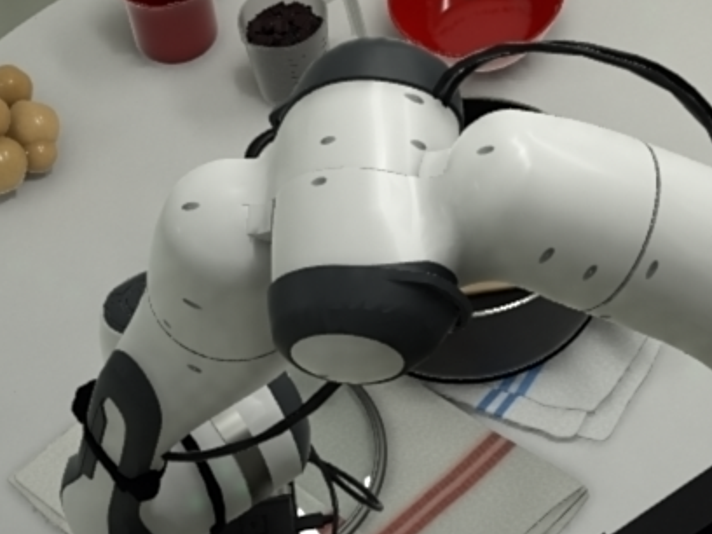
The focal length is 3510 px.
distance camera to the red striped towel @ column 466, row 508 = 2.8 m
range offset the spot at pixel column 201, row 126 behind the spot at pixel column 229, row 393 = 0.9 m
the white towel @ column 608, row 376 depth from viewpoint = 2.9 m
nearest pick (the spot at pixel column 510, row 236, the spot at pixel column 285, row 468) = the spot at pixel column 510, row 236
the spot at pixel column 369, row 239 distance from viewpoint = 2.1 m
